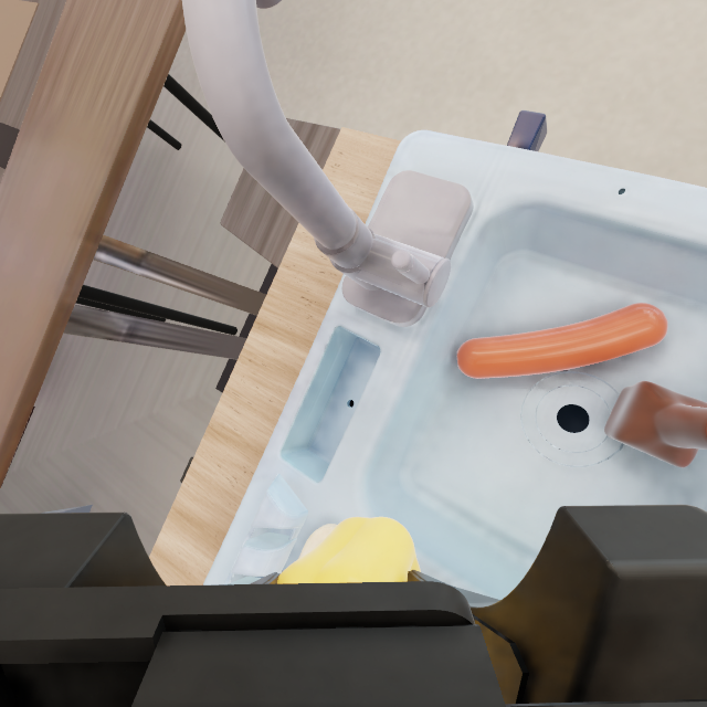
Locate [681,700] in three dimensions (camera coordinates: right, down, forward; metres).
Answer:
(0.030, 0.032, 0.037)

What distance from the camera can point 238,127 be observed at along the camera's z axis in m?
0.116

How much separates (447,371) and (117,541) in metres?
0.247

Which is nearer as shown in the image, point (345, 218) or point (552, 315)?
point (345, 218)

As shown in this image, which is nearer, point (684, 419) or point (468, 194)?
point (684, 419)

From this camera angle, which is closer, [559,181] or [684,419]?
[684,419]

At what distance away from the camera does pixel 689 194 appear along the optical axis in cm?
19.6

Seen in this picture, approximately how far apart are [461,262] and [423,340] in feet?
0.167

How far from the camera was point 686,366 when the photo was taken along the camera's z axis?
9.21 inches

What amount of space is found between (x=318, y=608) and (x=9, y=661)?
1.06 inches

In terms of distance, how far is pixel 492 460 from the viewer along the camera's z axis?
266mm

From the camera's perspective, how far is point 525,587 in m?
0.061

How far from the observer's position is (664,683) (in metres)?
0.049

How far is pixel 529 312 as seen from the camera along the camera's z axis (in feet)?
0.881

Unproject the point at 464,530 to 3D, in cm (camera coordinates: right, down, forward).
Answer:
(7.2, 11.6, 26.3)

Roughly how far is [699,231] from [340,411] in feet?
0.737

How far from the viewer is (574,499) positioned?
0.247 m
